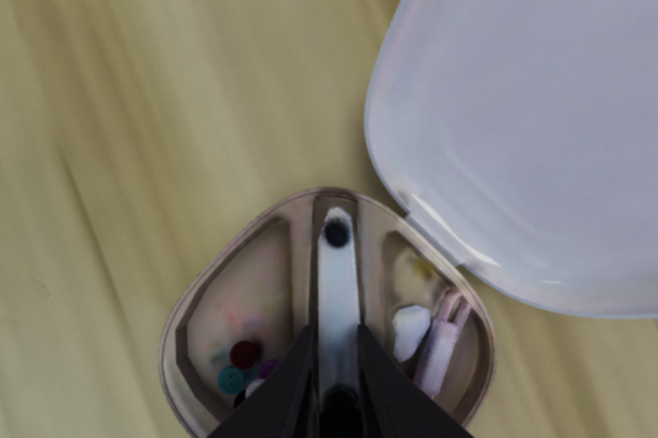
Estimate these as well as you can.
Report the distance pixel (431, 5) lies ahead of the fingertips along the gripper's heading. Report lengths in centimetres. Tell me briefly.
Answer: Pixel (431, 5): 1.7cm.
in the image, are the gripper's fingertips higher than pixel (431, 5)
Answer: No.
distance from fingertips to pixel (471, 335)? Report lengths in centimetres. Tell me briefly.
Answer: 5.8cm.
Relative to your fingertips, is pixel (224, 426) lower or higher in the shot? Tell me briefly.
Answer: Pixel (224, 426) is lower in the shot.
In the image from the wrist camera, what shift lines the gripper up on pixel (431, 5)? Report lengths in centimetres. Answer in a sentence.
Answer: The move is 2.7cm to the right and 10.4cm up.
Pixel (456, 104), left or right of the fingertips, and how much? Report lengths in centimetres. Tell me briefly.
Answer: 4.1cm to the right, more or less.
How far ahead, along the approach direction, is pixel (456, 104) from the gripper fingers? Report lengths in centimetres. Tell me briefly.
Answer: Roughly 2.2cm ahead of the tips.
